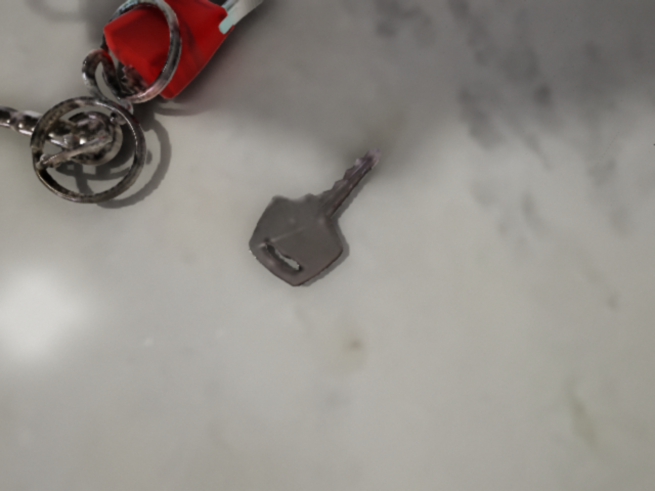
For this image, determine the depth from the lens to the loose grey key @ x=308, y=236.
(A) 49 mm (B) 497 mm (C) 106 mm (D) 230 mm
(C) 106 mm

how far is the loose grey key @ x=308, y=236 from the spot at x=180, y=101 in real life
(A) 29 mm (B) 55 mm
(B) 55 mm

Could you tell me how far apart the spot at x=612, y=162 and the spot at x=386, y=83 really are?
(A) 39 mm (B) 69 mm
(B) 69 mm

